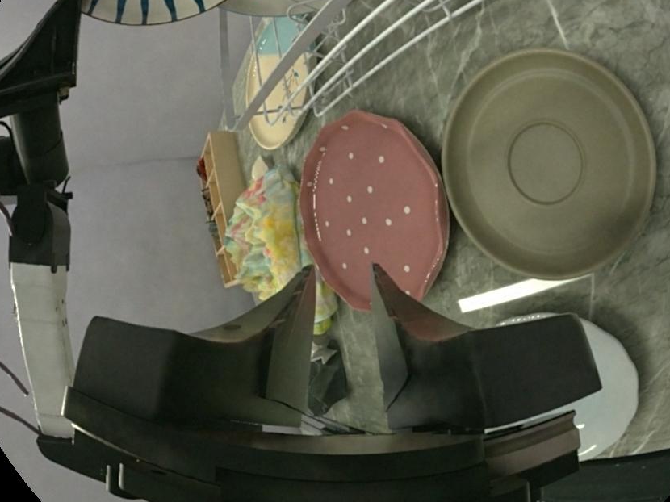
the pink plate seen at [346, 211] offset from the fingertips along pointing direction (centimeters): 12
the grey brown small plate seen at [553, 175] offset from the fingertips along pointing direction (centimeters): 4
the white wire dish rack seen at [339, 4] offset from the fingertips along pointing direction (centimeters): 8
